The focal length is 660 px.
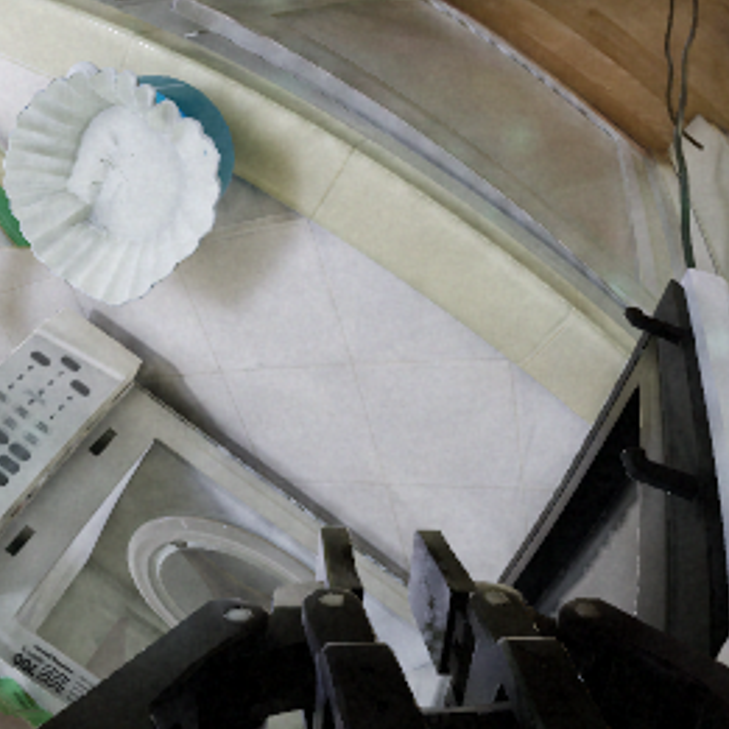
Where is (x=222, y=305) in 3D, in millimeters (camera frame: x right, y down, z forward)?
(-99, -43, 461)

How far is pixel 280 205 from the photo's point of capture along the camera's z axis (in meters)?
0.405

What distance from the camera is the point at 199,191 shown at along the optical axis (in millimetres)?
360

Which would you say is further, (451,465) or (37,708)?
(451,465)

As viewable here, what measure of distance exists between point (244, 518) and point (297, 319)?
0.554ft

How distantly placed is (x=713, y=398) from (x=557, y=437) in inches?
7.97

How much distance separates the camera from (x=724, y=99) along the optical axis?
3.325 feet

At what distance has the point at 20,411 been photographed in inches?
15.69

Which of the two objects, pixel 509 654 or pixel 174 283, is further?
pixel 174 283

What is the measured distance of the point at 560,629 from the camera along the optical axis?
0.122 m

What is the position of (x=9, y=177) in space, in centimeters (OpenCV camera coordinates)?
(-20.8, -12.6, 35.5)

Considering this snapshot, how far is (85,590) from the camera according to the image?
2.022 feet

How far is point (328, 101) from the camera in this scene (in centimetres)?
46.9

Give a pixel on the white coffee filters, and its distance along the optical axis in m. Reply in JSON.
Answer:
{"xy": [107, 199], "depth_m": 0.387}

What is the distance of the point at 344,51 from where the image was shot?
54.2 centimetres

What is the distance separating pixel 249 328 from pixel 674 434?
305 mm

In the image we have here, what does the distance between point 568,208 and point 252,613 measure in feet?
1.765
